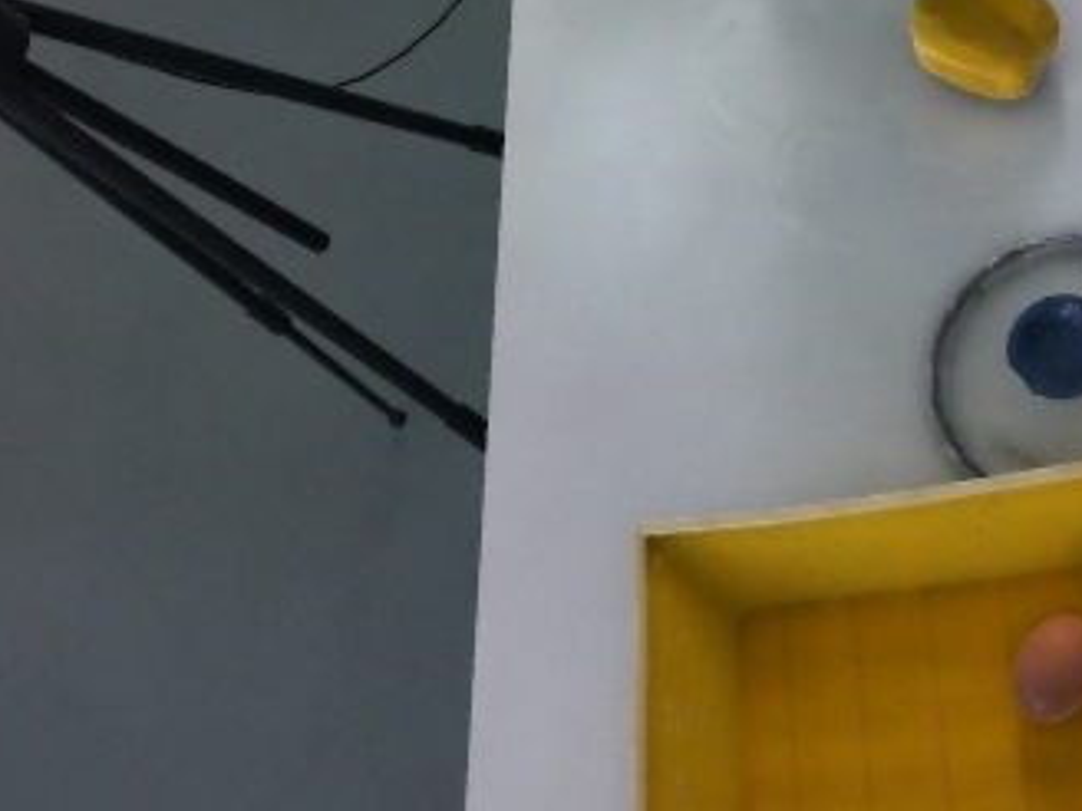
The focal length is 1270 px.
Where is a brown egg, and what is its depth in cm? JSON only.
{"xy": [1047, 664], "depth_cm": 65.5}
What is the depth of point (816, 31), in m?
0.892
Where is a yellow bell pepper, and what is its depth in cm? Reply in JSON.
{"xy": [981, 41], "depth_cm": 77.4}
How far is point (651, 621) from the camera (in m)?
0.734
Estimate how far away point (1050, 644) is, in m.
0.660
